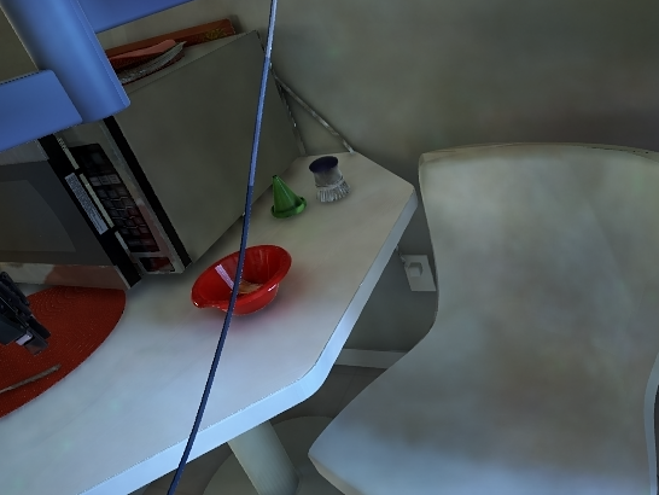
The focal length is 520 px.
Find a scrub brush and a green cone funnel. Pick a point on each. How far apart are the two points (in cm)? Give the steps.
Scrub brush: pixel (336, 187), depth ≈ 100.2 cm
Green cone funnel: pixel (281, 193), depth ≈ 98.7 cm
Offset in the image plane ≈ 10.2 cm
Depth offset = 100.2 - 98.7 = 1.5 cm
Straight-line distance = sqrt(offset in the image plane^2 + depth offset^2) = sqrt(10.2^2 + 1.5^2) = 10.3 cm
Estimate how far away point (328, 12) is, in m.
1.046
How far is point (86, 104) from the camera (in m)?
0.202
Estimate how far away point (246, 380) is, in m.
0.627
